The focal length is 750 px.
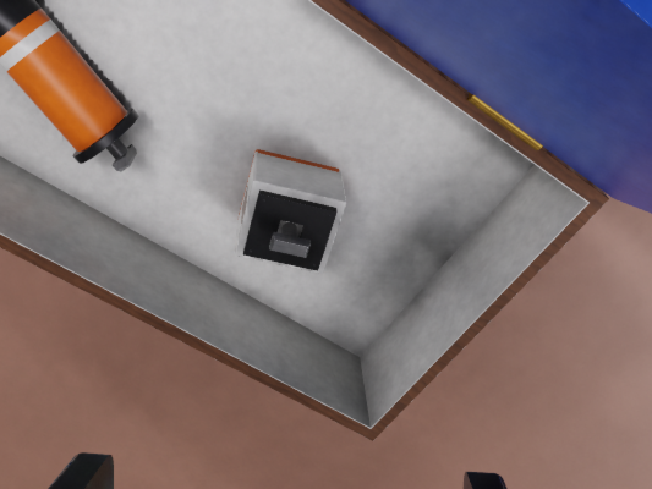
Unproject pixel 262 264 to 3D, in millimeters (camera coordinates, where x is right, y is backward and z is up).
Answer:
(-36, -419, -11)

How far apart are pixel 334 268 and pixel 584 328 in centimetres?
18.5

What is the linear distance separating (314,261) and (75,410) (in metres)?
0.241

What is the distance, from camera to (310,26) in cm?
35.6

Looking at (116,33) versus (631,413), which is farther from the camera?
(631,413)

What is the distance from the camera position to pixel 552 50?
181 millimetres

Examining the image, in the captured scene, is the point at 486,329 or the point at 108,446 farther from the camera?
the point at 108,446

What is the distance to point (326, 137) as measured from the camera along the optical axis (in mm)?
384

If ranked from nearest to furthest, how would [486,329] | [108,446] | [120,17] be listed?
[120,17], [486,329], [108,446]

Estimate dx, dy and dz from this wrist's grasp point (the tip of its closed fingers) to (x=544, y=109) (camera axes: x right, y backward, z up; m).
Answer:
(0.080, -0.089, 0.099)

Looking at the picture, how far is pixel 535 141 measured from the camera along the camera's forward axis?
32.1 cm

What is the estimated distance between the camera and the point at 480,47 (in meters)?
0.223

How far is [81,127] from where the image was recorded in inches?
13.40

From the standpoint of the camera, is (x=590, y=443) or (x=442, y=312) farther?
(x=590, y=443)

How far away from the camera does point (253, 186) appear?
0.350m

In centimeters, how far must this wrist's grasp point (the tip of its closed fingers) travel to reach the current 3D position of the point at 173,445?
39.0

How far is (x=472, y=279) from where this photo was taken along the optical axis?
1.282ft

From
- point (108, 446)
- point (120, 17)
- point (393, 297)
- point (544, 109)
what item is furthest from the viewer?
point (108, 446)

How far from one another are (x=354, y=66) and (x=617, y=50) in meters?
0.225

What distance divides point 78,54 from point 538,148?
212mm

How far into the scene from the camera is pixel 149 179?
1.279ft

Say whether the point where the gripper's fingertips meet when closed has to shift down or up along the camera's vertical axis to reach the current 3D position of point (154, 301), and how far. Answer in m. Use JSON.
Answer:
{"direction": "up", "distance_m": 0.026}

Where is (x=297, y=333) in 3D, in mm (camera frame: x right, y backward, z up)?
(-16, -430, -51)

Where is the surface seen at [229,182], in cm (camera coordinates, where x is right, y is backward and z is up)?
(-5.1, -39.3, 3.3)

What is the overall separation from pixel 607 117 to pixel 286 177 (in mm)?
181

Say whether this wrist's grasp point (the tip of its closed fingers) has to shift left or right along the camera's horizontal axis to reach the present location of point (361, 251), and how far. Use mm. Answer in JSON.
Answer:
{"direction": "right", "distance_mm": 27}

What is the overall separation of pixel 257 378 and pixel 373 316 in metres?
0.091
